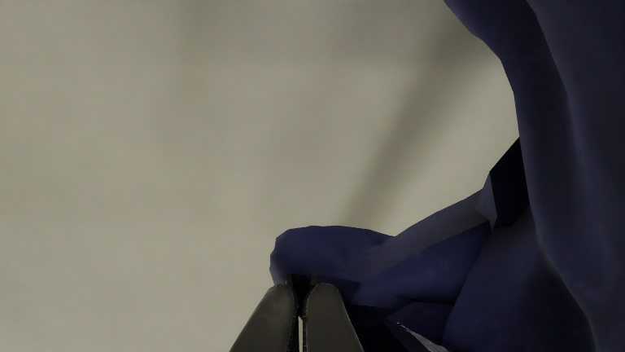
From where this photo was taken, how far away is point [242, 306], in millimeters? approximately 287 mm
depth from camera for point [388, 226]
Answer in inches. approximately 8.6 in
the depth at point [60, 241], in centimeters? approximately 27.2 cm
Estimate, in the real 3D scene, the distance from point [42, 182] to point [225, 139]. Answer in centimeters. approximately 9.5 cm
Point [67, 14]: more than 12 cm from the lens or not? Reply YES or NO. YES
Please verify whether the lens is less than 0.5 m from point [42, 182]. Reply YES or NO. YES
